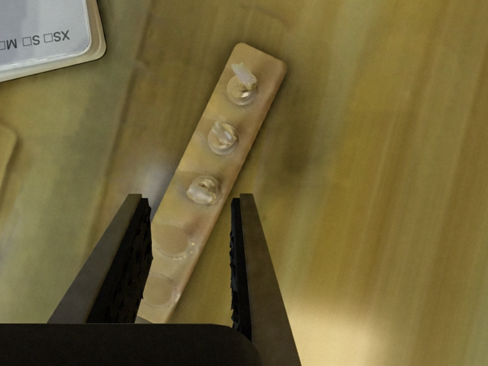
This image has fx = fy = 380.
A grasp on the nail holder at pixel <205, 186> requires a jaw opening of about 1.2 cm.
